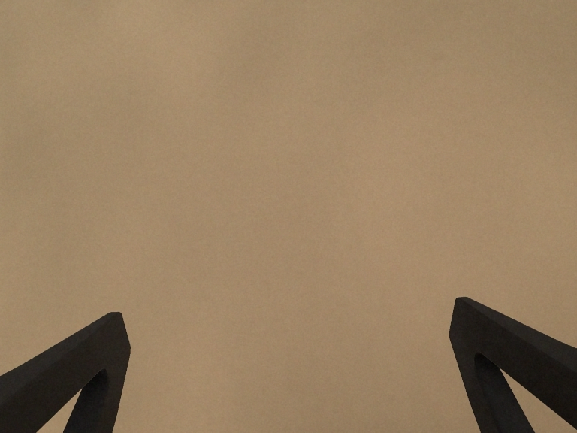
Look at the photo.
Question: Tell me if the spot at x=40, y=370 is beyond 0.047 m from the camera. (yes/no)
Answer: Yes

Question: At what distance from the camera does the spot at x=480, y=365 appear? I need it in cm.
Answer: 10.3 cm

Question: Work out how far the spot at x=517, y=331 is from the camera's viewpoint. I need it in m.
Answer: 0.087 m

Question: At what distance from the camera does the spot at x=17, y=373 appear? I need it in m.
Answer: 0.076 m

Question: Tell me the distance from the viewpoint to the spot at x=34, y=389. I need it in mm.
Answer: 74 mm

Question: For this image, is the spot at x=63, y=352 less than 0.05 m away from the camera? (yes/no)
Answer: No

